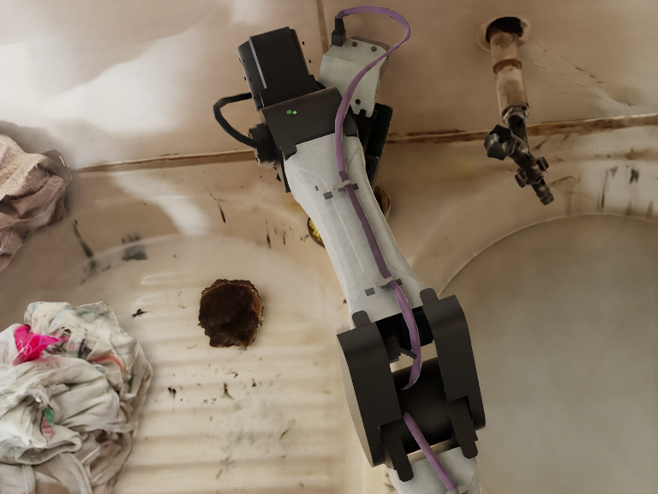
**I'm checking: the wall tap near (514, 112) further than 400 mm from the camera?**
yes

**how far away is the wall tap near (514, 112) from the dark tap handle near (500, 140)
I need it in mm. Digits only.**
62

**Work out which of point (418, 224) and the dark tap handle near (500, 140) is closer to the camera.**
dark tap handle near (500, 140)

**How far into the scene is point (230, 266), counting from the camera in mm? Digits only.**
1297

**dist point (558, 189) to point (418, 224) in mm? Digits only.**
177

**How far from the camera would you say point (289, 382) is in mm? Digits only.**
1189

**Can you tell me whether point (82, 268) or point (311, 183) is closer to the camera?**
point (311, 183)

**how much deeper in the frame is point (558, 189) than point (326, 235)
I need it in mm. Digits only.**
431

